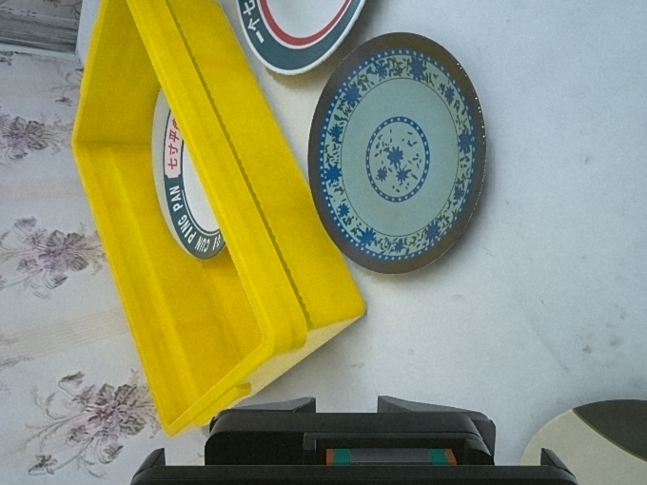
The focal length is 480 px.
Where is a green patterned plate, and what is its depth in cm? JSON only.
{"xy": [386, 174], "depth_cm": 33.8}
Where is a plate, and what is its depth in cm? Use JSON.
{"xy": [165, 109], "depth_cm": 53.8}
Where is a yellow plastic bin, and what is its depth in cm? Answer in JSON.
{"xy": [255, 203], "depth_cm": 36.1}
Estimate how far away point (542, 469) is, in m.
0.109
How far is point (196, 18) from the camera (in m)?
0.433
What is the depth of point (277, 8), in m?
0.398
